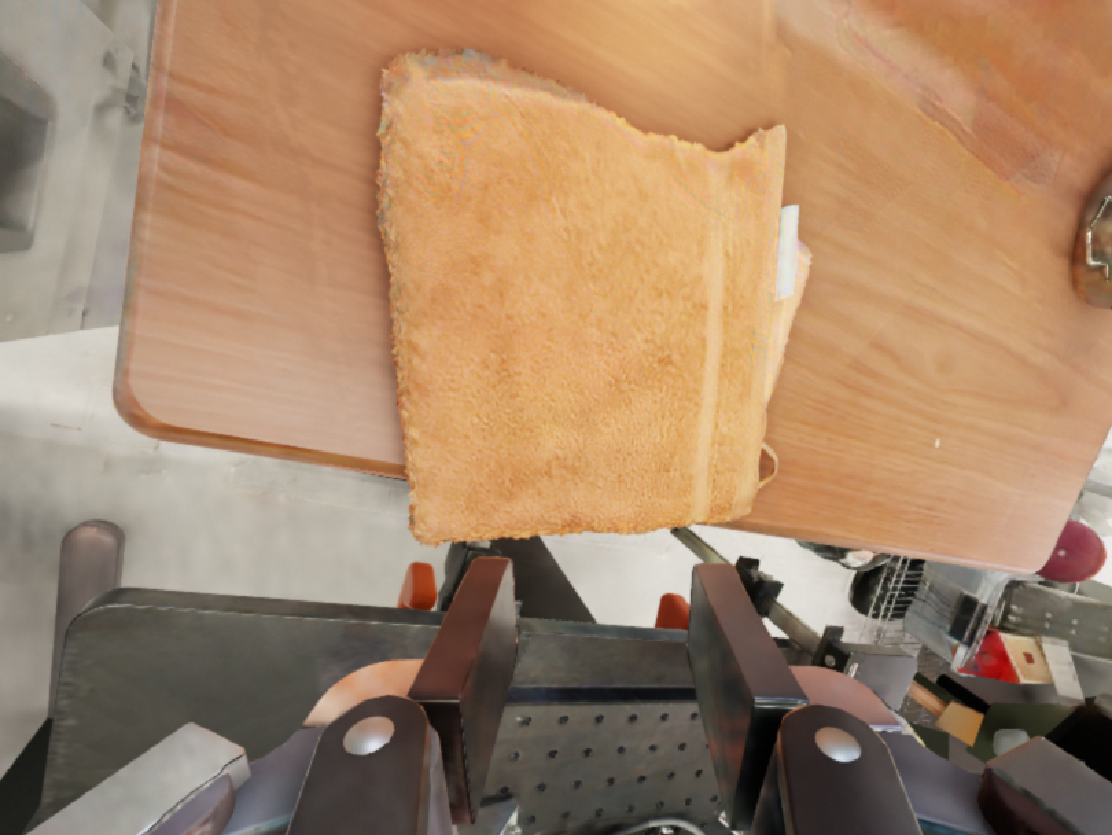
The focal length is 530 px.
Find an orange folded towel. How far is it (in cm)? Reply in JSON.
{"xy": [525, 197], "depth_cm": 19.8}
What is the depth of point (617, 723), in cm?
34.6
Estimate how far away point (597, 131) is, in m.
0.201
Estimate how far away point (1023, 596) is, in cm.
128.4
